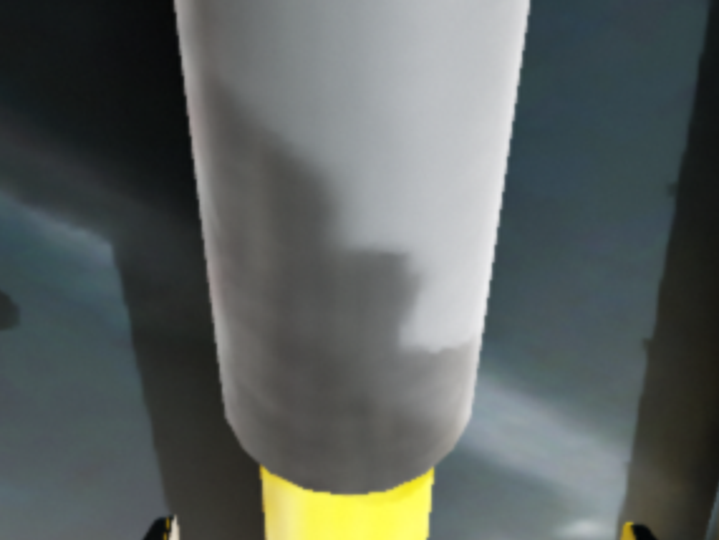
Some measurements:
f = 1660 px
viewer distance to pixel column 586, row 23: 132 millimetres
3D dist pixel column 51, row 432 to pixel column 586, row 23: 81 millimetres
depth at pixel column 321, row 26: 93 millimetres
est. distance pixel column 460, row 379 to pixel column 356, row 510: 22 millimetres
